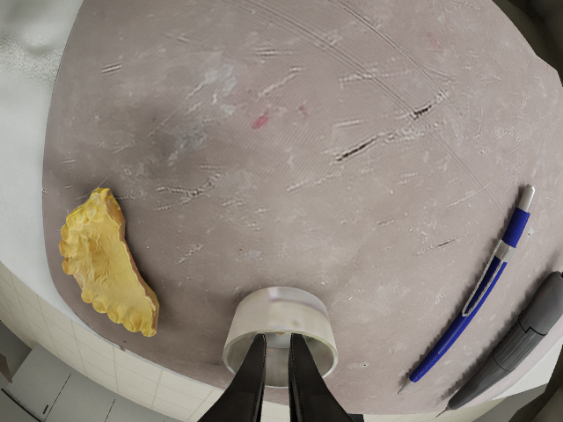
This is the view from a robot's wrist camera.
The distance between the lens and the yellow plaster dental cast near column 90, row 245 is 84 mm.
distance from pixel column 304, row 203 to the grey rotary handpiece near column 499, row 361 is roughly 193 mm
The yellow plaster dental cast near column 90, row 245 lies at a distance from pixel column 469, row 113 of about 159 mm.
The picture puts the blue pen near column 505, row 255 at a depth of 79 mm.
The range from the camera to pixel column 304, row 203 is 84 mm.
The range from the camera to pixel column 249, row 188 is 82 mm.
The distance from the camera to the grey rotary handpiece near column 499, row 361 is 110 mm.
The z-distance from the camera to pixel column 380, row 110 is 71 mm.
